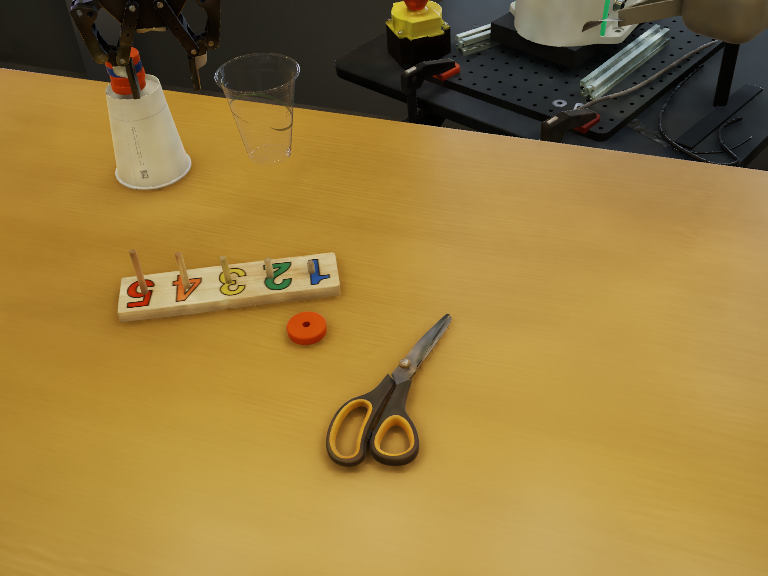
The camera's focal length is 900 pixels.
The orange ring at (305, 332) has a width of 0.04 m.
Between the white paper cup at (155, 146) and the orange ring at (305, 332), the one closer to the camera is the orange ring.
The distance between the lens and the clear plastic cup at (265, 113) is 1.00 m.
